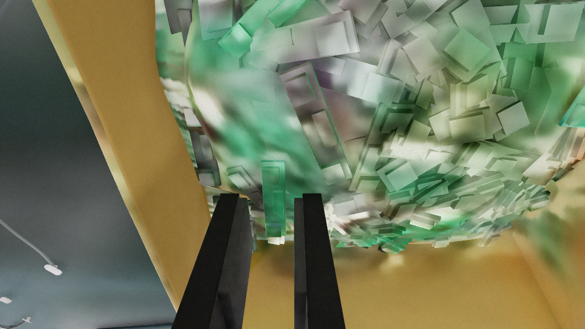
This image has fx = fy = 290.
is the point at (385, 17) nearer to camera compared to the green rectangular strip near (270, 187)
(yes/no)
yes

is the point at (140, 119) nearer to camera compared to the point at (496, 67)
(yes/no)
no

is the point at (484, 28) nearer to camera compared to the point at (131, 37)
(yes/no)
yes

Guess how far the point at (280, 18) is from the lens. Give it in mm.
around 74 mm

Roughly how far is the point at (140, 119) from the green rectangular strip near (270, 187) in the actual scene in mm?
around 50 mm

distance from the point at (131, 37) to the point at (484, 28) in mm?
around 100 mm

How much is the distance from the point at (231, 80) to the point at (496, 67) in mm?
around 71 mm

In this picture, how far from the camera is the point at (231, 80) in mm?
around 84 mm

